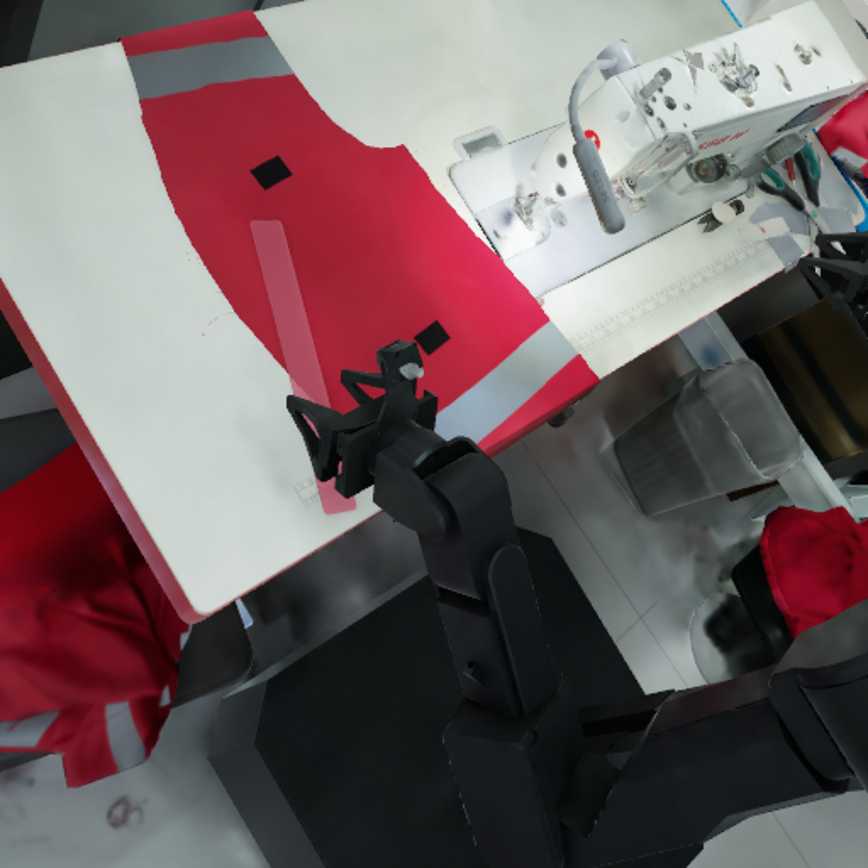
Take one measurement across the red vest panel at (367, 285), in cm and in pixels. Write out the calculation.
Real size ≈ 55.9 cm
Opposite edges: (149, 31), (506, 448)
Apparent size = sqrt((506 - 149)^2 + (448 - 31)^2) = 549 px
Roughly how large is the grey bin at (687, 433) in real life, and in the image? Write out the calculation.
Real size ≈ 36.2 cm
Opposite edges: (625, 491), (781, 401)
Apparent size = sqrt((781 - 625)^2 + (491 - 401)^2) = 180 px
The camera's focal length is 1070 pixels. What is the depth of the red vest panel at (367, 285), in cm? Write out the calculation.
Distance from the camera = focal length * real size / apparent size = 1070 * 55.9 / 549 = 108.9 cm
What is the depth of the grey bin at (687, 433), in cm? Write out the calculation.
Distance from the camera = focal length * real size / apparent size = 1070 * 36.2 / 180 = 215.2 cm
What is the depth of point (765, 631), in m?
1.941
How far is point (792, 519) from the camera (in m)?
1.986
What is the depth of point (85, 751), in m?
1.170
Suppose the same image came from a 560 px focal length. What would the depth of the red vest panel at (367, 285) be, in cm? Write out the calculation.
Distance from the camera = focal length * real size / apparent size = 560 * 55.9 / 549 = 57.0 cm
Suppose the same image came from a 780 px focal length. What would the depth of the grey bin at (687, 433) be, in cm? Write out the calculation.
Distance from the camera = focal length * real size / apparent size = 780 * 36.2 / 180 = 156.9 cm
